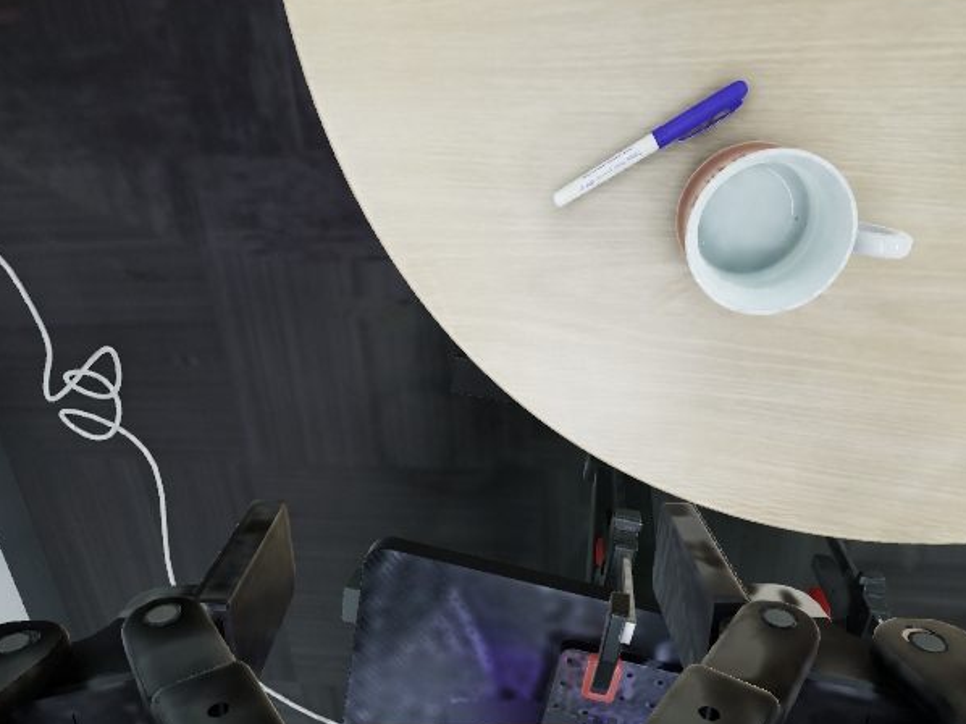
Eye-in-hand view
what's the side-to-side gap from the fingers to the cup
right by 18.6 centimetres
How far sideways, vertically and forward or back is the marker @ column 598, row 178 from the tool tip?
right by 8.0 centimetres, then up by 6.2 centimetres, then forward by 37.6 centimetres
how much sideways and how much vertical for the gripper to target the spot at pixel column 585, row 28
right by 6.8 centimetres, then up by 15.3 centimetres
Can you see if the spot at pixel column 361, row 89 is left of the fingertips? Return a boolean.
true
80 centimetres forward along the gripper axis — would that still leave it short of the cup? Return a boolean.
false
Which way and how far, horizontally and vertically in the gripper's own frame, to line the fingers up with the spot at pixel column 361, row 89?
left by 8.4 centimetres, then up by 11.9 centimetres
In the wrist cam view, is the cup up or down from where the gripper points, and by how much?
up by 3.7 centimetres
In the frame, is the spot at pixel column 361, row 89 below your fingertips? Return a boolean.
false
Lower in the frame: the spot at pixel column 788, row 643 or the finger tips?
the spot at pixel column 788, row 643
